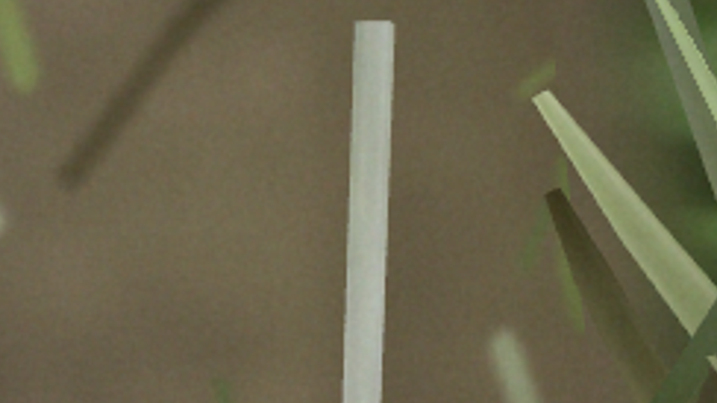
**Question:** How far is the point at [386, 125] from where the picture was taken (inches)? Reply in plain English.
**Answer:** The range from the camera to the point at [386, 125] is 4.6 in.

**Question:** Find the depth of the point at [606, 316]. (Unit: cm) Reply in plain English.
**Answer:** The camera is separated from the point at [606, 316] by 11.4 cm.

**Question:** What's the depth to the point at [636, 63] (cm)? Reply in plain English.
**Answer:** The distance from the camera to the point at [636, 63] is 10.6 cm.

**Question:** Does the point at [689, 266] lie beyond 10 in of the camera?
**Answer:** nope

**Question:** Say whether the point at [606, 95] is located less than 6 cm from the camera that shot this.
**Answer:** nope

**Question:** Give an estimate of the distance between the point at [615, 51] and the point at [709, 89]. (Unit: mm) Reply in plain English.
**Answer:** The vector from the point at [615, 51] to the point at [709, 89] has a length of 20 mm.

